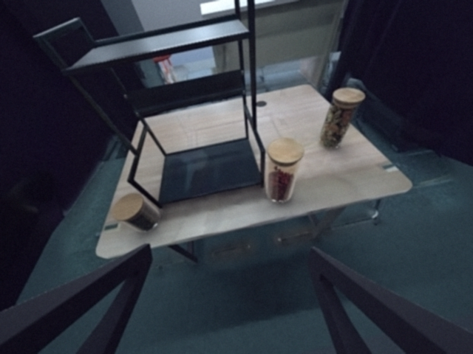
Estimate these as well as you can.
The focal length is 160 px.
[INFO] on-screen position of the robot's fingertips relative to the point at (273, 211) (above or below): Below
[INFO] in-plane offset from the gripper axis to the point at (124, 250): 26.3cm left, 21.8cm down
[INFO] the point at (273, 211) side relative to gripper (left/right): Right
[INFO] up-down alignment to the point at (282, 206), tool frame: 12.8cm down
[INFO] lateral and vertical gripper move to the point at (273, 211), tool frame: 9.8cm right, 13.7cm down
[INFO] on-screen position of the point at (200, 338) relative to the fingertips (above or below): Below
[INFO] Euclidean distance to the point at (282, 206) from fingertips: 33.2cm
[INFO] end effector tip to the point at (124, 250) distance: 41.3cm
